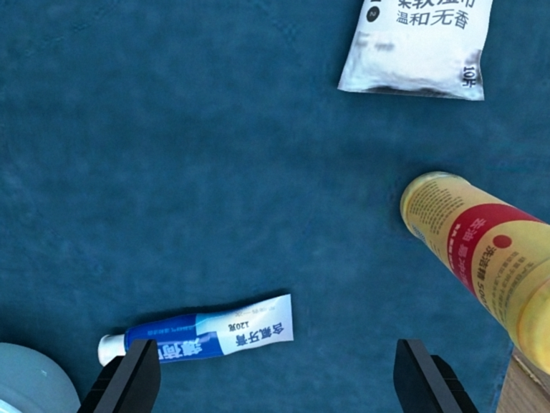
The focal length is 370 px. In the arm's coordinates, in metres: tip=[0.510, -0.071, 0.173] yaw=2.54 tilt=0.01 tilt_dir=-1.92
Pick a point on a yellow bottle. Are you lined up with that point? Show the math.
Yellow bottle: pixel (506, 250)
Spot straight below the gripper: (276, 192)
Offset right in the picture ≈ 0.121 m
Offset up in the picture ≈ 0.011 m (as if seen from straight overhead; perspective puts the point's pixel below the landing spot)
Picture right, in the arm's axes = (cos(yaw), sin(yaw)) = (cos(2.54), sin(2.54)) = (-0.824, 0.566)
Picture up, in the arm's axes = (-sin(yaw), cos(yaw)) = (-0.566, -0.824)
Move = offset right × picture right + offset up × picture up = 0.121 × (-0.824, 0.566) + 0.011 × (-0.566, -0.824) = (-0.106, 0.059) m
Target = tip + move = (0.510, -0.071) + (-0.106, 0.059) = (0.404, -0.012) m
Length of the move = √((-0.106)² + 0.059²) = 0.121 m
Lined up (within 0.02 m)? 0.121 ≥ 0.02, so no
